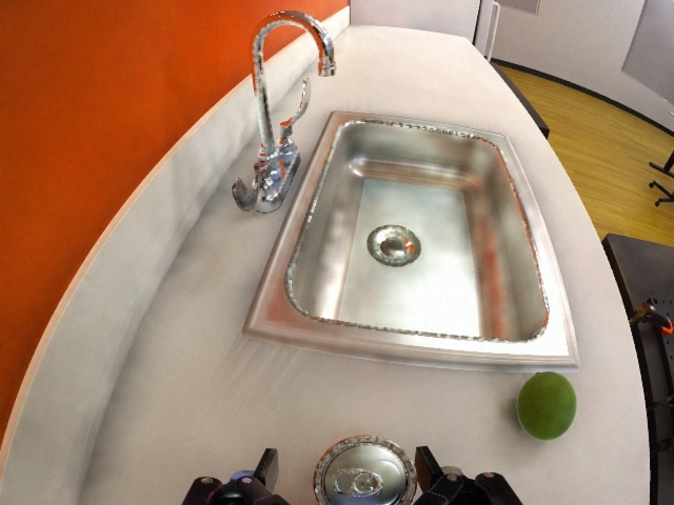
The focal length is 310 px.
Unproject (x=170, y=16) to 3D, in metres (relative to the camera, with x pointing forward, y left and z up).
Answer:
(0.249, 0.193, 0.273)

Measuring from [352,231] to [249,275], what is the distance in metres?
0.23

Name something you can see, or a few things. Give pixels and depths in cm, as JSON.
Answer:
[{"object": "green lime", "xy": [542, 392], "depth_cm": 19.7}, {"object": "faucet spout", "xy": [314, 28], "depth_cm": 25.0}, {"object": "faucet handle", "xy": [246, 204], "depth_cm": 29.3}]

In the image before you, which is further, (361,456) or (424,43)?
(424,43)

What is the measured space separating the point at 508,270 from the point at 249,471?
0.43 metres

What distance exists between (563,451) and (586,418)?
0.153 feet

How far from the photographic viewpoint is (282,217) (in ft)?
1.29

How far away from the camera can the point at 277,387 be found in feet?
0.85

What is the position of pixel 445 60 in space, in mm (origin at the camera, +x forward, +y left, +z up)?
(882, -374, 660)

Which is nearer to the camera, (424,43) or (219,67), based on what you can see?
(219,67)

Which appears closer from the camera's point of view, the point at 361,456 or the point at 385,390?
the point at 361,456

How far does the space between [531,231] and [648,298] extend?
279mm

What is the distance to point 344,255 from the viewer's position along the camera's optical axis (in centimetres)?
49.2

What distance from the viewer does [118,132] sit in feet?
0.78

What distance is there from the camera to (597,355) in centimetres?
25.7

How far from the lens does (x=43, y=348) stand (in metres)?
0.16

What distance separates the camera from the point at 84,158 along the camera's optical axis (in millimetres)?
203

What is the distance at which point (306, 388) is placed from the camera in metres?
0.26
